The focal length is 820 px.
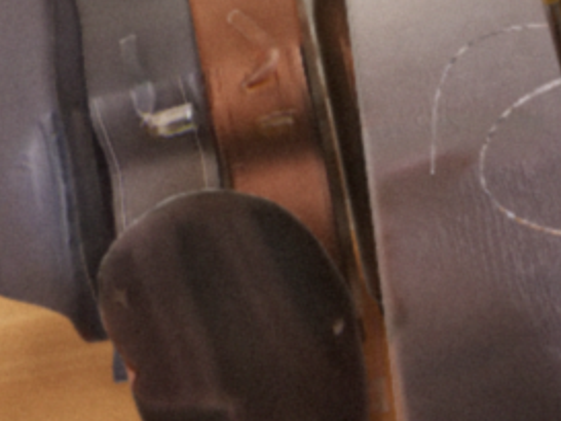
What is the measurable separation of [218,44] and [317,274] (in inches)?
15.71

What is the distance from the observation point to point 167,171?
1307mm

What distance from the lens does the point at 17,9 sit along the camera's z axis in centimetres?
132.3

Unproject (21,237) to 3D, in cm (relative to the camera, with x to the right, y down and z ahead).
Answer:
(-40.6, 4.2, 129.8)

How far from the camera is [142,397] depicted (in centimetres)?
116.9

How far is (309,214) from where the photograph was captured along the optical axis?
126.0 centimetres

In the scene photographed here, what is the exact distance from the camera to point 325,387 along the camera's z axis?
1.139 meters

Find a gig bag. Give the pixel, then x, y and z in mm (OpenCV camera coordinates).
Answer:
(91,163), at (-299, -75, 1306)

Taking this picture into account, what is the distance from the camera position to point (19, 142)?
131.4 cm

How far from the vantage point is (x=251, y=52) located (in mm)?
1264

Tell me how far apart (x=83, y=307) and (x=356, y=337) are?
458mm

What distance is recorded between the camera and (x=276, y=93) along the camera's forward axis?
1.246 meters

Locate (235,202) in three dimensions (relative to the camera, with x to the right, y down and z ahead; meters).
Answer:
(-0.065, -0.012, 1.189)
